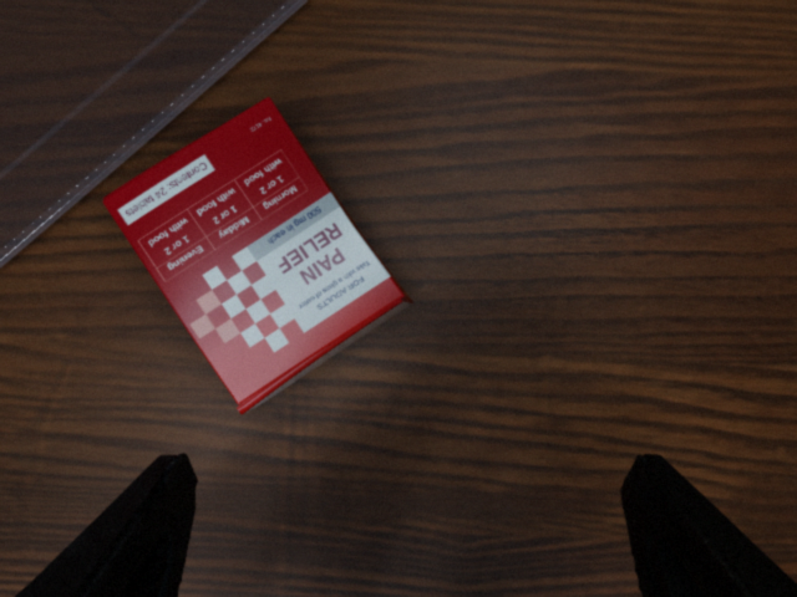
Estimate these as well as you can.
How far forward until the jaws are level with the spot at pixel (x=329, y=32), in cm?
~17.4 cm
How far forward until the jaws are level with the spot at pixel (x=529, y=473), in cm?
~6.2 cm
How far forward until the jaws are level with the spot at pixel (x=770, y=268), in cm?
~11.7 cm
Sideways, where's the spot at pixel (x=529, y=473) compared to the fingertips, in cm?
5.0 cm right
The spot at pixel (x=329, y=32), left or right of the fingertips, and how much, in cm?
3.1 cm left
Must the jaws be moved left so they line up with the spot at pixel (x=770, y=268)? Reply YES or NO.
NO
